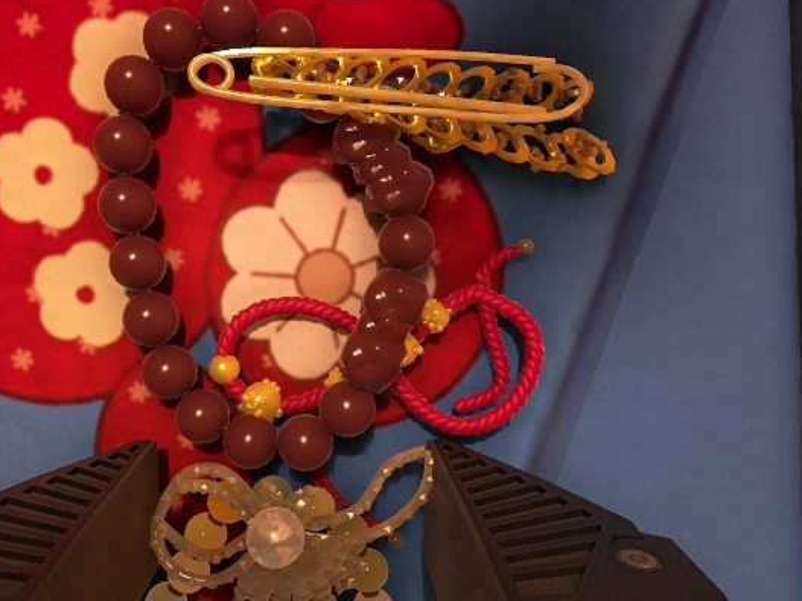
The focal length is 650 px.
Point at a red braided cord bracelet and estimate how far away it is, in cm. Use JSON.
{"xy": [486, 423], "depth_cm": 13.5}
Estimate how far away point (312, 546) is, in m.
0.130
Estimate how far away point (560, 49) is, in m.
0.132
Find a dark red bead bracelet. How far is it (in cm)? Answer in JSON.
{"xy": [136, 92], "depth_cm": 12.3}
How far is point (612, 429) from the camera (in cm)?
14.4
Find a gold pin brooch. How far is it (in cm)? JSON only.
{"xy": [274, 82], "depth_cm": 11.7}
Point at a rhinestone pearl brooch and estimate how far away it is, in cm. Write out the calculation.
Location: (277, 524)
Opposite edges: (150, 546), (397, 527)
Size in pixels = sqrt((397 - 150)^2 + (546 - 527)^2) = 248 px
Actual size ≈ 4.9 cm
Distance from the camera = focal length * actual size / size in pixels = 650 * 4.9 / 248 = 12.8 cm
